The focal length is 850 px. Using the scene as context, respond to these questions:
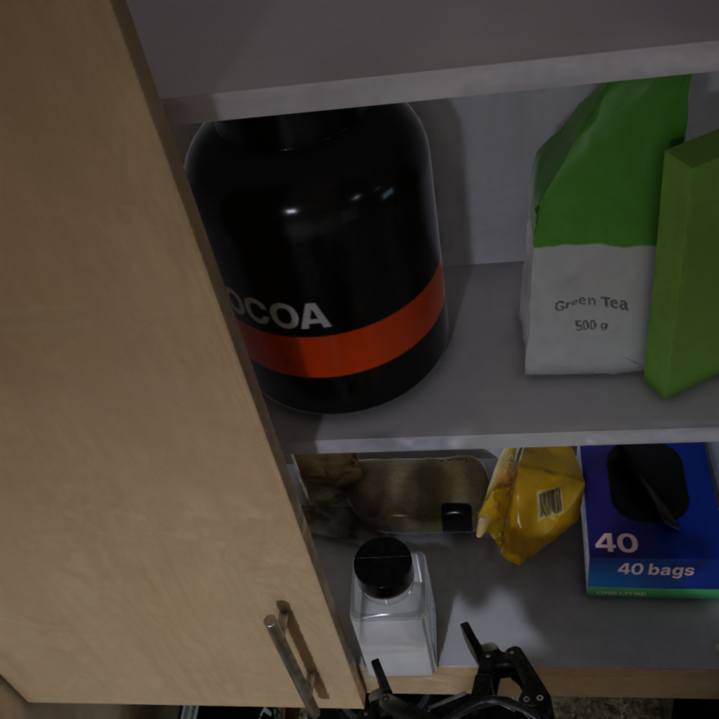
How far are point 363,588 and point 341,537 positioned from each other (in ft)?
0.711

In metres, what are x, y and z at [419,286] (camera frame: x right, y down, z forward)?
(0.048, -0.059, 0.680)

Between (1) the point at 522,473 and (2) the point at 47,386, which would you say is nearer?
(2) the point at 47,386

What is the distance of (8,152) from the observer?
0.454 metres

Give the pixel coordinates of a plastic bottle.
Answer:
(393, 632)

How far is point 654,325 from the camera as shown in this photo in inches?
26.12

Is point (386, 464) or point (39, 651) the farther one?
point (386, 464)

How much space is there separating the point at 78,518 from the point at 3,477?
7.1 cm

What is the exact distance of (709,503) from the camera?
0.890 m

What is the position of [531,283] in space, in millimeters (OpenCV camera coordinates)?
(136, -60, 670)

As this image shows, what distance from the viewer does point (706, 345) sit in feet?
2.204

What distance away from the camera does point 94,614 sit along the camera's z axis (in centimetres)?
83.0

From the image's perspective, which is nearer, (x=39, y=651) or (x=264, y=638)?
(x=264, y=638)

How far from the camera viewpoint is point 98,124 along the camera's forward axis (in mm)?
437

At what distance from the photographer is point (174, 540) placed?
72.0 centimetres

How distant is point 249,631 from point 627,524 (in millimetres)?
403

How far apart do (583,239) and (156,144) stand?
0.340 m

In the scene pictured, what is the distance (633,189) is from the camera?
60.8 cm
